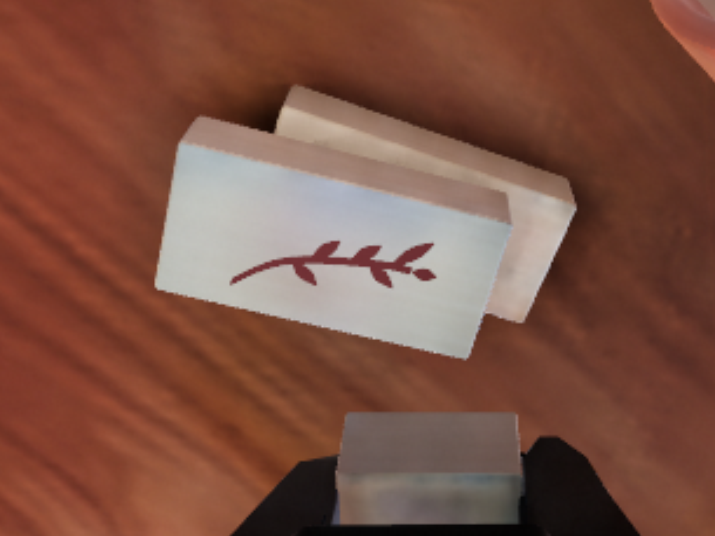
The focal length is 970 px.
range to pixel [453, 347]: 0.187 m.
lens-to-white rectangular block seen at [324, 235] distance: 0.178 m.
measured depth of pixel [191, 174]: 0.174 m.
